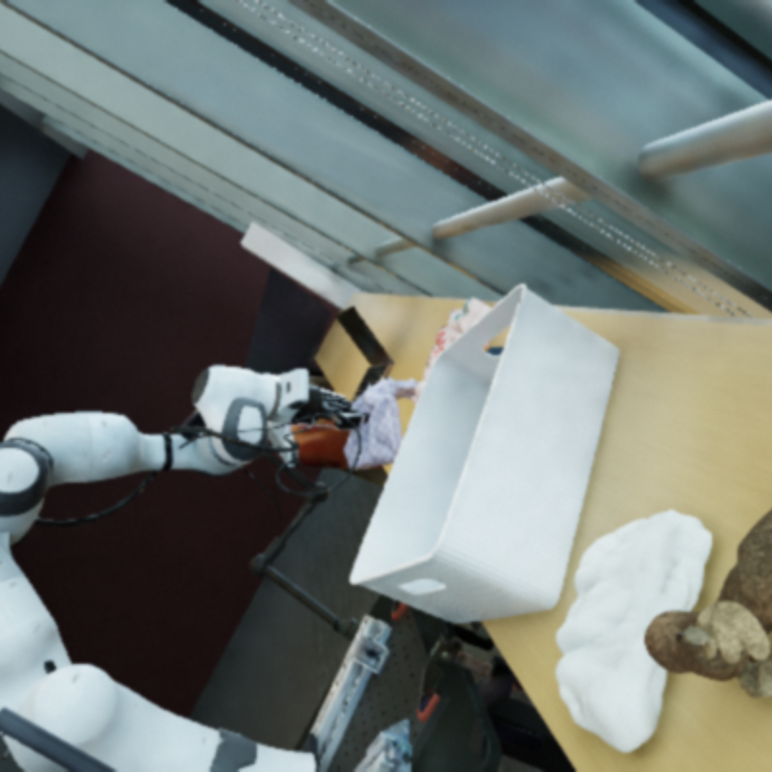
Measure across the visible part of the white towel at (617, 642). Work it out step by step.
Physical size ≈ 19.9 cm
Edges: (589, 731), (660, 513)
Apparent size = √((660 - 589)² + (731 - 513)²) = 229 px
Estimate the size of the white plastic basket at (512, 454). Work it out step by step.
Physical size ≈ 42.5 cm
Edges: (442, 618), (561, 310)
Apparent size = √((561 - 442)² + (618 - 310)²) = 330 px
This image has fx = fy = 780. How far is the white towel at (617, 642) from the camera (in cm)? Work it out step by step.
Depth = focal length × physical size / apparent size = 780 × 19.9 / 229 = 67.8 cm
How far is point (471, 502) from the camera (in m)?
0.852
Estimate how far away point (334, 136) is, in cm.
168.2
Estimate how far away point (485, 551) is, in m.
0.841
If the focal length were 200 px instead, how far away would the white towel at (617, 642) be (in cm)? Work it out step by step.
Depth = focal length × physical size / apparent size = 200 × 19.9 / 229 = 17.4 cm
